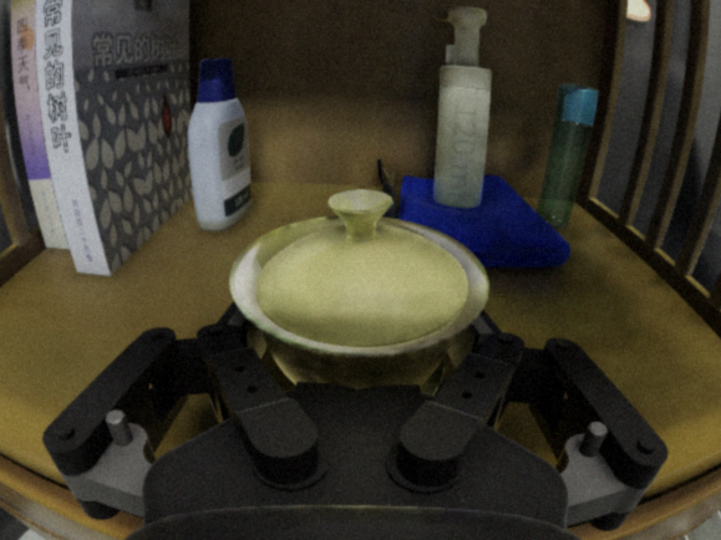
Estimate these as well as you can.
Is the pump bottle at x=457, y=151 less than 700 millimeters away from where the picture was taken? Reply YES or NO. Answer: YES
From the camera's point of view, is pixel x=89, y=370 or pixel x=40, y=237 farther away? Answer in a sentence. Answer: Pixel x=40, y=237 is the more distant one.
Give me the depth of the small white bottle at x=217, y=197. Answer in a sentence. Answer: It's 270 millimeters away.
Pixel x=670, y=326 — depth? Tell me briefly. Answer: Roughly 197 millimeters.
